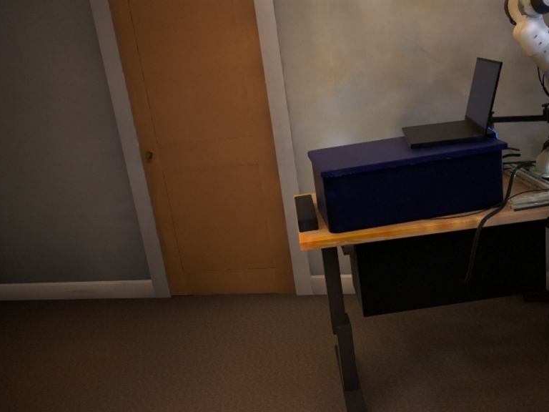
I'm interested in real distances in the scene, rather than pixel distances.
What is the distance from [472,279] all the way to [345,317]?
1.653ft

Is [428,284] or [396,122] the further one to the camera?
[396,122]

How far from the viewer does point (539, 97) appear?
274.8 centimetres

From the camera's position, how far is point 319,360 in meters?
2.714

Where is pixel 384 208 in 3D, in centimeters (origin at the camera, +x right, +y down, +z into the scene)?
(37.4, 0.8, 188.3)

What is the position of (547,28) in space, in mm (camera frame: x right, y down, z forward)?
(941, -611, 1886)

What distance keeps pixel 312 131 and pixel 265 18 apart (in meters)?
0.652

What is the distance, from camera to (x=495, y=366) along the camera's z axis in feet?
8.001

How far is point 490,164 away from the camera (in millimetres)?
1863

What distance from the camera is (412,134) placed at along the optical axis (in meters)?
2.112

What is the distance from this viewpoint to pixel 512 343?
2.583 metres

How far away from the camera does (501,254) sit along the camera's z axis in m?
2.030

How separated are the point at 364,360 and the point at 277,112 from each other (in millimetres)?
1396

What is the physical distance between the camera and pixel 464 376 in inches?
94.81

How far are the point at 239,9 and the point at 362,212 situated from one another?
1633 mm

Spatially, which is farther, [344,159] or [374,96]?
[374,96]

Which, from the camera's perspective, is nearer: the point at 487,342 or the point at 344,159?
the point at 344,159
